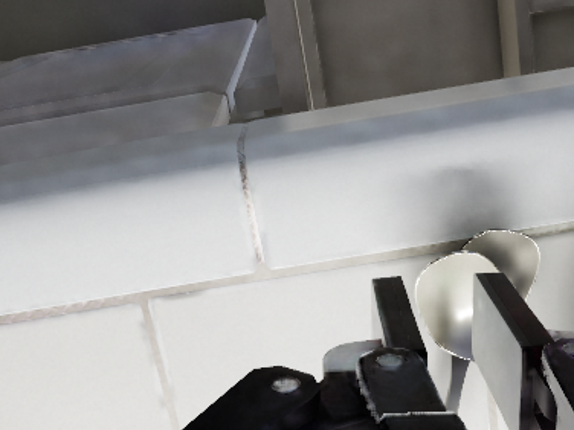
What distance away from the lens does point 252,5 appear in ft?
3.645

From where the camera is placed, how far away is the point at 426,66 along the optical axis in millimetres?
404

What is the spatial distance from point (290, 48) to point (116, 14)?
0.873 m

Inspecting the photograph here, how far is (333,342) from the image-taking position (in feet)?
0.829

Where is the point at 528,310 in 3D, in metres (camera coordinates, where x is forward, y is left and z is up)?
(0.149, -0.049, -0.019)

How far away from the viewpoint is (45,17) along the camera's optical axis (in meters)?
1.112

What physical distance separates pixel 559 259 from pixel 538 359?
0.119m

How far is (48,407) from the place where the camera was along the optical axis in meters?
0.259

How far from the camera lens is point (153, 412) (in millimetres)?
260

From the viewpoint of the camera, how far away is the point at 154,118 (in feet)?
1.240

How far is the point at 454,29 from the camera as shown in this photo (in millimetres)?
397

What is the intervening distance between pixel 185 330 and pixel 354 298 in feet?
0.189

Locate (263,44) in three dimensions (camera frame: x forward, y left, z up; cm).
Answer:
(63.6, 2.0, 14.7)

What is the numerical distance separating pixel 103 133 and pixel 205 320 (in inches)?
5.86

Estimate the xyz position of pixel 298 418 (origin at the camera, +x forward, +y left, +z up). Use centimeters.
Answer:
(11.7, -0.2, -3.2)

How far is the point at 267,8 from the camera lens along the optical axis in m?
0.305
